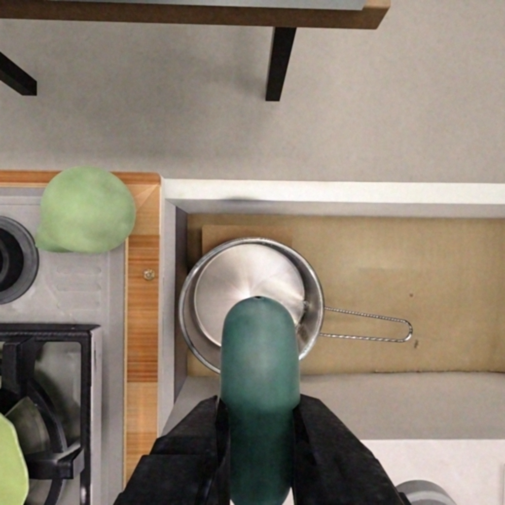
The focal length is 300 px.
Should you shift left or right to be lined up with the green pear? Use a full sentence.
To line up with the green pear, the gripper must shift left.
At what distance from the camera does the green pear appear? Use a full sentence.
Measured from the camera, the green pear is 12.8 cm away.
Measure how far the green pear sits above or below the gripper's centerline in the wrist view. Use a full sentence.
In the end effector frame, the vertical misalignment between the approach axis and the green pear is 7.5 cm up.
